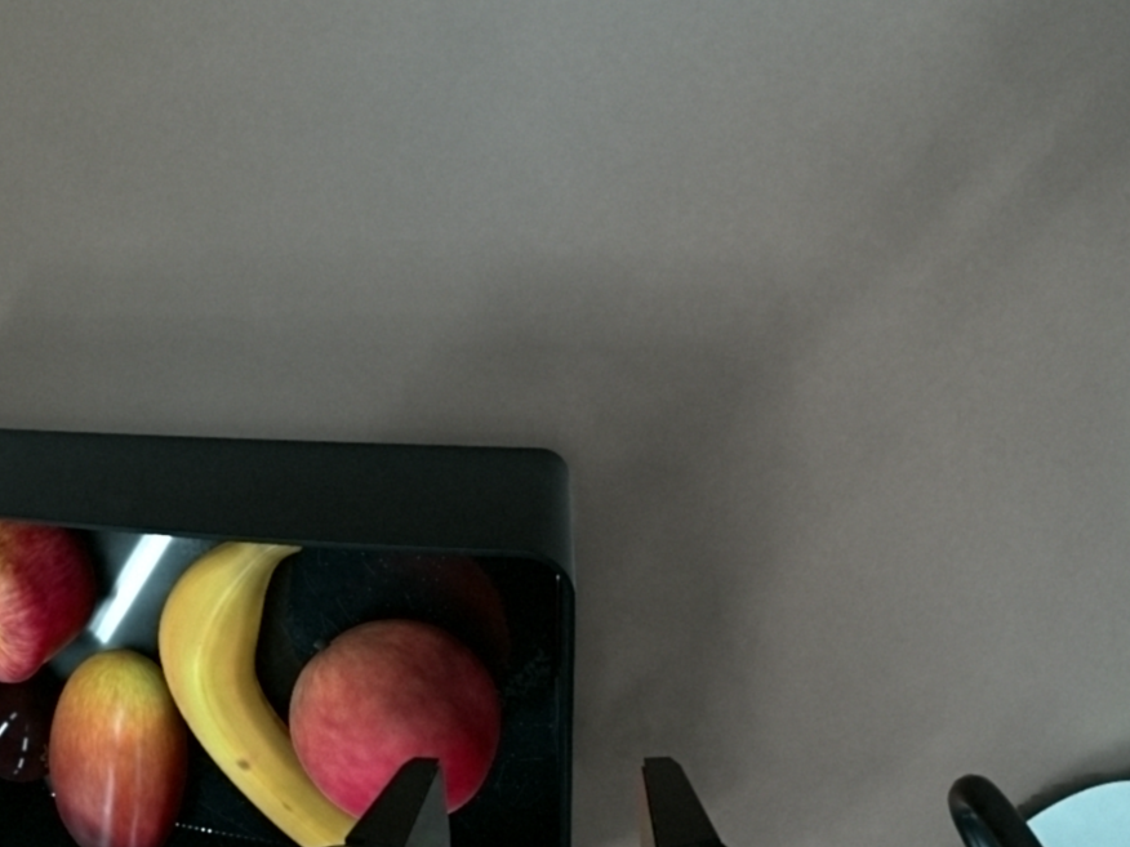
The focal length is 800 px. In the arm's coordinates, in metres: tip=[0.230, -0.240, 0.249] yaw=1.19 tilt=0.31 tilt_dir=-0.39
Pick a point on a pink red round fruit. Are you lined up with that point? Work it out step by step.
Pink red round fruit: at (405, 692)
Where the gripper would land: (562, 497)
Gap right in the picture ≈ -0.055 m
Gap up in the picture ≈ -0.051 m
Picture right, in the arm's axes = (cos(yaw), sin(yaw)) = (cos(1.19), sin(1.19)) = (0.372, 0.928)
Picture up, in the arm's axes = (-sin(yaw), cos(yaw)) = (-0.928, 0.372)
Move = gap right × picture right + gap up × picture up = -0.055 × (0.372, 0.928) + (-0.051) × (-0.928, 0.372) = (0.027, -0.070) m
Target = tip + move = (0.230, -0.240) + (0.027, -0.070) = (0.257, -0.310) m
Length of the move = √(0.027² + (-0.070)²) = 0.075 m
Lined up (within 0.02 m)? 0.075 ≥ 0.02, so no
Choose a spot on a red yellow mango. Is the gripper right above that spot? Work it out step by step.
Red yellow mango: at (105, 741)
Where the gripper would land: (562, 497)
Gap right in the picture ≈ -0.197 m
Gap up in the picture ≈ -0.094 m
Picture right, in the arm's axes = (cos(yaw), sin(yaw)) = (cos(1.19), sin(1.19)) = (0.372, 0.928)
Picture up, in the arm's axes = (-sin(yaw), cos(yaw)) = (-0.928, 0.372)
Move = gap right × picture right + gap up × picture up = -0.197 × (0.372, 0.928) + (-0.094) × (-0.928, 0.372) = (0.014, -0.218) m
Target = tip + move = (0.230, -0.240) + (0.014, -0.218) = (0.244, -0.458) m
Length of the move = √(0.014² + (-0.218)²) = 0.218 m
Lined up (within 0.02 m)? 0.218 ≥ 0.02, so no
